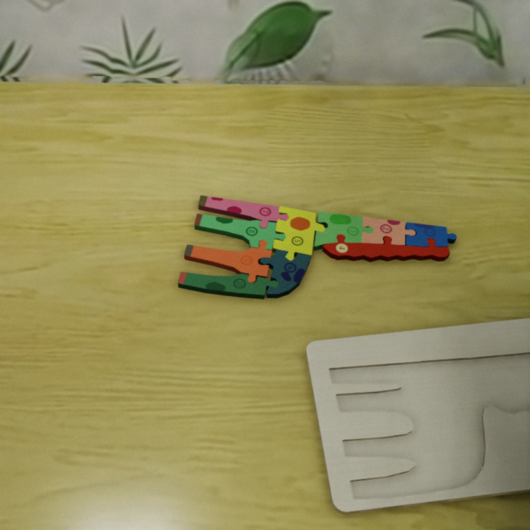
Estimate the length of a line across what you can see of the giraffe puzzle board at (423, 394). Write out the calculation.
True size ≈ 13.6 cm
Edges: (417, 329), (435, 503)
Size in pixels = √((435 - 417)² + (503 - 329)²) = 175 px
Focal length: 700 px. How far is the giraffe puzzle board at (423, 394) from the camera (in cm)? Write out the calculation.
Distance from the camera = focal length × true size / size in pixels = 700 × 13.6 / 175 = 54.4 cm
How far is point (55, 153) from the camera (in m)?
0.665
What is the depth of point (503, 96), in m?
0.750
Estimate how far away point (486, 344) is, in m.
0.550
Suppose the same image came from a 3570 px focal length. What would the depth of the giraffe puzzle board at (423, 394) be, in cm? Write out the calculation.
Distance from the camera = focal length × true size / size in pixels = 3570 × 13.6 / 175 = 277.4 cm
